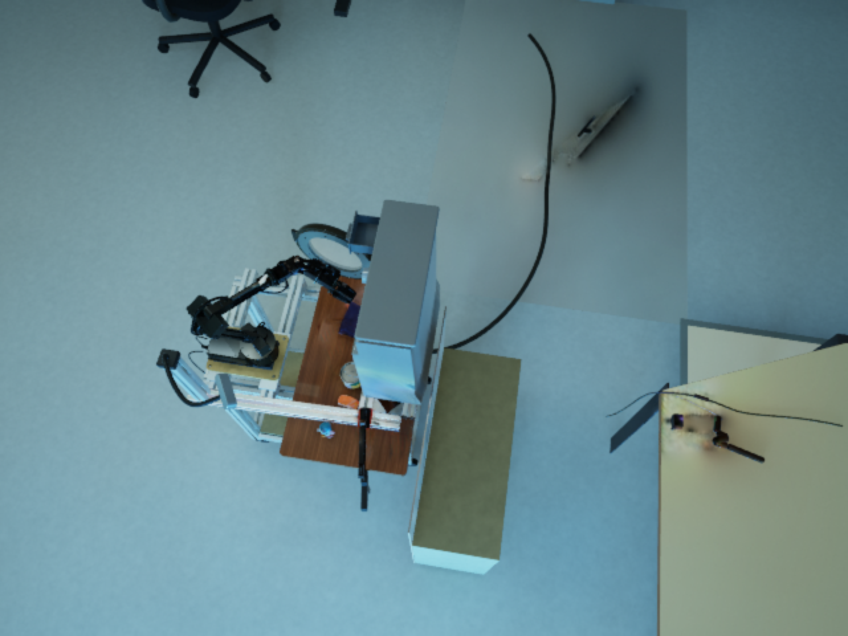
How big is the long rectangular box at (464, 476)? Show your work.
Physical size ≈ 72.2 cm
Edges: (450, 568), (483, 353)
Apparent size = sqrt((483 - 450)^2 + (568 - 353)^2) = 218 px
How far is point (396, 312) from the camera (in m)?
1.560
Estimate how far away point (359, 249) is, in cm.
169.8
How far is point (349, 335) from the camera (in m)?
2.057
